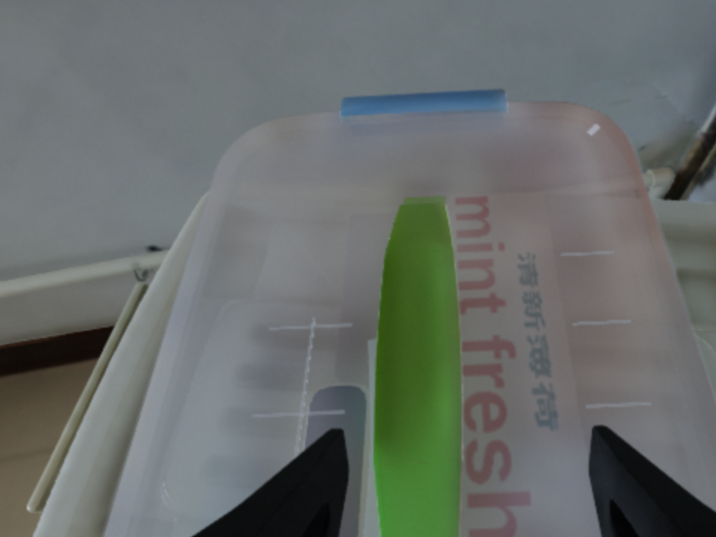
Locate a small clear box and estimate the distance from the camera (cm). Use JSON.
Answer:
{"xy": [401, 105], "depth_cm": 21.9}

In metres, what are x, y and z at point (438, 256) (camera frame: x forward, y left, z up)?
(0.160, -0.034, 0.005)

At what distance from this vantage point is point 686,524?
0.056 metres

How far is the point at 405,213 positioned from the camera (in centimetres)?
18.3

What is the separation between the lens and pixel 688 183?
2.165 feet

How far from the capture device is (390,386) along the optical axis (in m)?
0.143

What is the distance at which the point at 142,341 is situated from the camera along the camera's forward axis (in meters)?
0.384

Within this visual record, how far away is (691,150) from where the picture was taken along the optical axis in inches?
24.27

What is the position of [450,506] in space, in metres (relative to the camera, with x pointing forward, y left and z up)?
(0.127, -0.030, -0.066)

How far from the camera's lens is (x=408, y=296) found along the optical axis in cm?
15.6

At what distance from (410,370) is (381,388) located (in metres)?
0.010

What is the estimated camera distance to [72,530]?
33.3 cm
